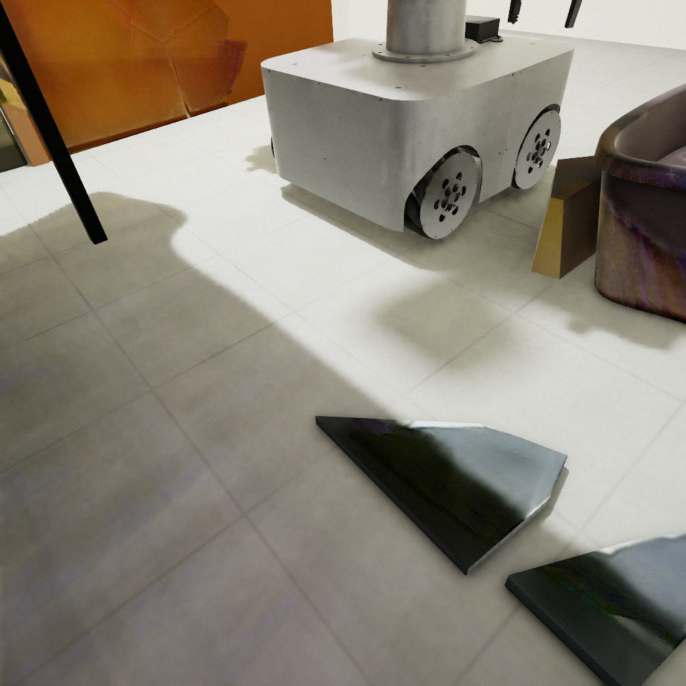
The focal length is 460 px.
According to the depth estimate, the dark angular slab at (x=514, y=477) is 61 cm from the camera.
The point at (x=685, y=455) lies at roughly 64 cm from the camera.
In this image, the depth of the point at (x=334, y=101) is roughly 95 cm.
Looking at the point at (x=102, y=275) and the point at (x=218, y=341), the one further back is the point at (x=102, y=275).
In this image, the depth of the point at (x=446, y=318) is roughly 88 cm.
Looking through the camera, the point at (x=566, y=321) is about 86 cm away.
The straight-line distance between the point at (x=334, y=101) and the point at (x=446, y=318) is 50 cm.
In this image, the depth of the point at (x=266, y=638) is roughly 51 cm.
